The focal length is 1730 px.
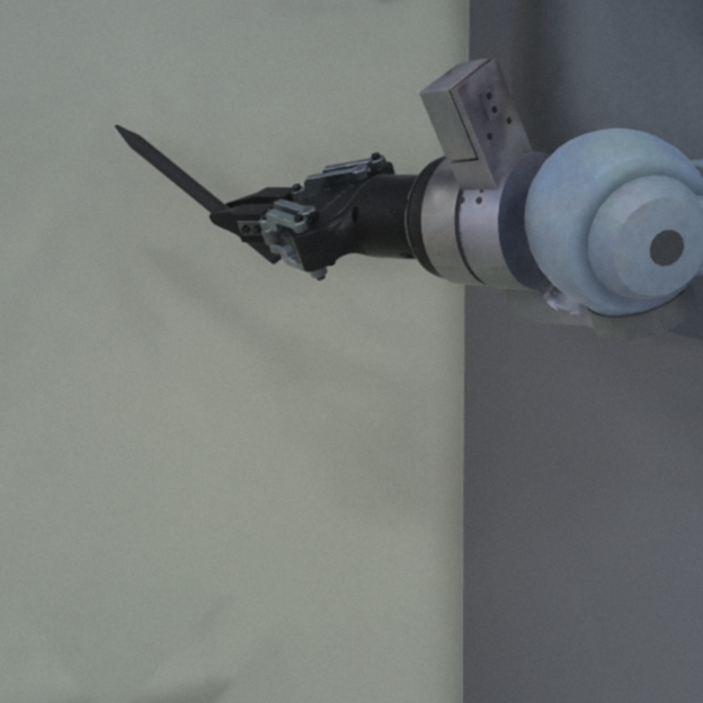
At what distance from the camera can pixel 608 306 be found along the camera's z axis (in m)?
0.89

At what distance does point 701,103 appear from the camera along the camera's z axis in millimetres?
1504

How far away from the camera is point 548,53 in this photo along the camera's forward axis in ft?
5.10

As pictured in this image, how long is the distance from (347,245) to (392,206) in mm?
43

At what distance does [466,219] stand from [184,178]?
24.6cm

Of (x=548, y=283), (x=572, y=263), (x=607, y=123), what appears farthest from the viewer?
(x=607, y=123)

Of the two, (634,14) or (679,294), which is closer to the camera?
(679,294)

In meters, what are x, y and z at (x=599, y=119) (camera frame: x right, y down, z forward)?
(0.216, -0.201, 1.507)

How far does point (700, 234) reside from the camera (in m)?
0.87

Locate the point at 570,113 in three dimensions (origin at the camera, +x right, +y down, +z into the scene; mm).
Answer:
(193, -210, 1525)

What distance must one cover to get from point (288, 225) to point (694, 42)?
64.4 cm

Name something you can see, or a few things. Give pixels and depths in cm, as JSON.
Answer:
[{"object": "pen", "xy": [149, 151], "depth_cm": 110.8}]

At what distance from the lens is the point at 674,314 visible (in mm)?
906

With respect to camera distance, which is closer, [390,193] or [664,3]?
[390,193]

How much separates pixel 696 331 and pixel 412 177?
0.71m

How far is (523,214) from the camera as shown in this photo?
0.94 m

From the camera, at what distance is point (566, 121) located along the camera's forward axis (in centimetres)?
153.0

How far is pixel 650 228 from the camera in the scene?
0.86m
